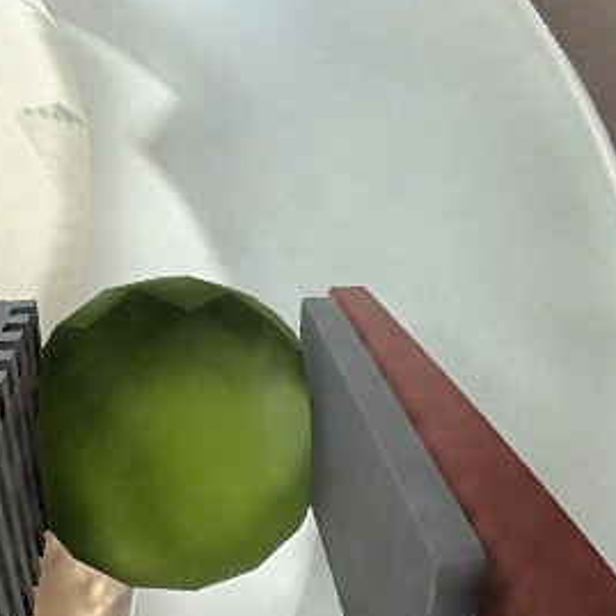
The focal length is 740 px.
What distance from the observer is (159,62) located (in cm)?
11.9

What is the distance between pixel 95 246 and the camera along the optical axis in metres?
0.124

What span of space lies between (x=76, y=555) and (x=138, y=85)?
0.273 ft

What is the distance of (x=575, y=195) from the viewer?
0.098 metres

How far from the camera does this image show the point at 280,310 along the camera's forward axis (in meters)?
0.119

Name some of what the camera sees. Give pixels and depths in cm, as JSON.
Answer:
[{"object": "lime", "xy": [154, 395], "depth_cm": 6.1}]

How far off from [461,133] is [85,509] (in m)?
0.073

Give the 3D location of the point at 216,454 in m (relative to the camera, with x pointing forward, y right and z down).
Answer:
(0.061, -0.008, 0.012)

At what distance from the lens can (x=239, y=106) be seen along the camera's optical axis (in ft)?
0.385

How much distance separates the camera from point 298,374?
2.74 inches

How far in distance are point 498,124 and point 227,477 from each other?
66 millimetres

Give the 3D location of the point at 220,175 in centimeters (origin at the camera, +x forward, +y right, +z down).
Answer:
(12.1, -1.4, -2.2)

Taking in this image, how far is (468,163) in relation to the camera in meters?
0.103

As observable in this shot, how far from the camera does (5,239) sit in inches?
3.52

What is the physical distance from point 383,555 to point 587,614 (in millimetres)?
16
